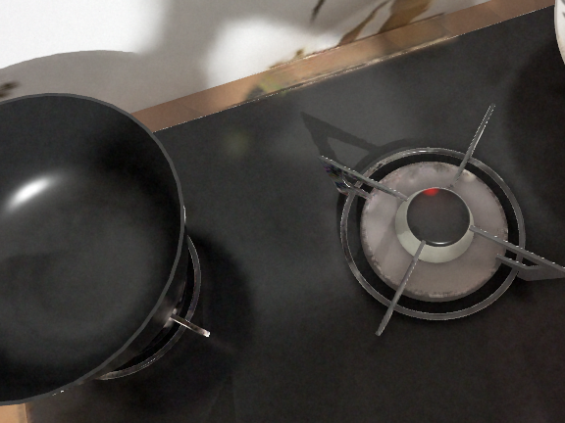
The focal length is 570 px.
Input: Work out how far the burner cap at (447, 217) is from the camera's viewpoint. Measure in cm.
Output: About 42.2 cm
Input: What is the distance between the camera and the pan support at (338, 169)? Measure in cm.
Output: About 43.8 cm
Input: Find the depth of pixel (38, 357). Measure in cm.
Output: About 39.7 cm
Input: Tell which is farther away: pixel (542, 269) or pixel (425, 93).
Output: Pixel (425, 93)
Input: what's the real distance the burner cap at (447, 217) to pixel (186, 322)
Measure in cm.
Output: About 20.6 cm
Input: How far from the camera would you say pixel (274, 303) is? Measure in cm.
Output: About 45.4 cm
